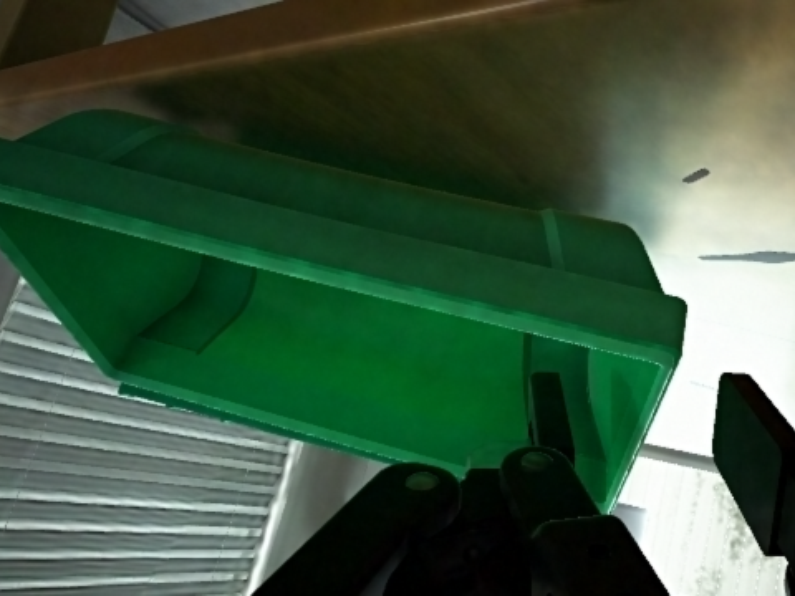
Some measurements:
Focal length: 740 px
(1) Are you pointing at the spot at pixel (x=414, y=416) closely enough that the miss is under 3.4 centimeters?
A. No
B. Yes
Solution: A
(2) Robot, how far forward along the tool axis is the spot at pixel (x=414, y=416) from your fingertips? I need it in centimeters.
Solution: 1.9 centimeters
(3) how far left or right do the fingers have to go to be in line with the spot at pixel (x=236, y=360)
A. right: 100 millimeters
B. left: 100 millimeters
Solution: B
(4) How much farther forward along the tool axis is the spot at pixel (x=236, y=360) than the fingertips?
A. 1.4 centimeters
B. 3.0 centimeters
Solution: B
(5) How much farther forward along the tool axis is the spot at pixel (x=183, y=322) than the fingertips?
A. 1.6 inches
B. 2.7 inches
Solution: A
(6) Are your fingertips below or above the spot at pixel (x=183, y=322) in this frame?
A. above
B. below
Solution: B
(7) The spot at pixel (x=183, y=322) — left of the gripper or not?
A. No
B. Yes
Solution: B
